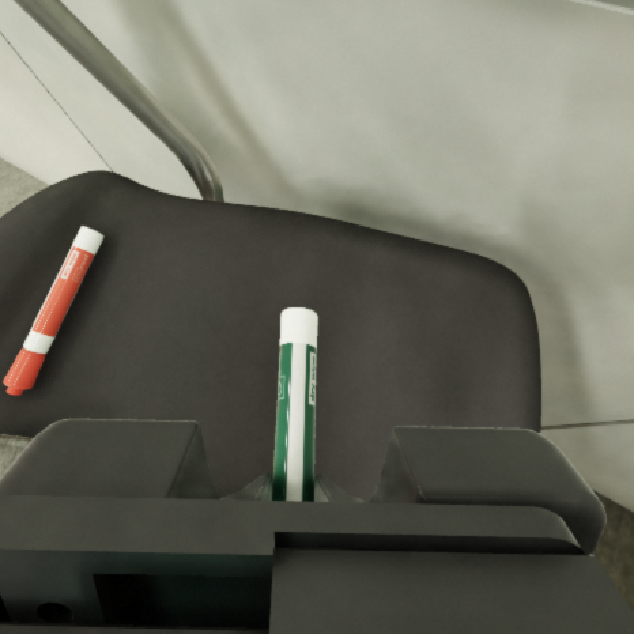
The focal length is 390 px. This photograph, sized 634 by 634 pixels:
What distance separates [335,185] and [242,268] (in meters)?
0.16

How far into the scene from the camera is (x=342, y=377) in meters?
0.25

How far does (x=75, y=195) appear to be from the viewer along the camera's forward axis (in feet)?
0.97

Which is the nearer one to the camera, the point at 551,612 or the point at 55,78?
the point at 551,612

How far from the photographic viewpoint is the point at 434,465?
0.05 m

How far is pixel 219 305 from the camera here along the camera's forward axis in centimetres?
26.6

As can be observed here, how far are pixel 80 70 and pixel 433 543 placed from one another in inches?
23.01

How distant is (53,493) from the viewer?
41mm

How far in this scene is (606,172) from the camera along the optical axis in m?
0.23

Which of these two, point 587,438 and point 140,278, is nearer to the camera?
point 140,278

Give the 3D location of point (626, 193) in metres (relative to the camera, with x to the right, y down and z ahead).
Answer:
(0.183, -0.077, 0.235)

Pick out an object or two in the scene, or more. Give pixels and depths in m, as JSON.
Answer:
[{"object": "green marker", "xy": [289, 483], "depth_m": 0.148}, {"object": "red marker", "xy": [63, 295], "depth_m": 0.262}]

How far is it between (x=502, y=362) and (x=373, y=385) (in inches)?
3.23

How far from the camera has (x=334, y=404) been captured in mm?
250

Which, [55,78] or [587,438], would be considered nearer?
[55,78]

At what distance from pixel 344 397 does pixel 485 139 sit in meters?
0.19

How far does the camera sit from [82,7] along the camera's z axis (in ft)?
1.03

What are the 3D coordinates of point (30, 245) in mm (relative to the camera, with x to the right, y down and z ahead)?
(-234, -61, 295)
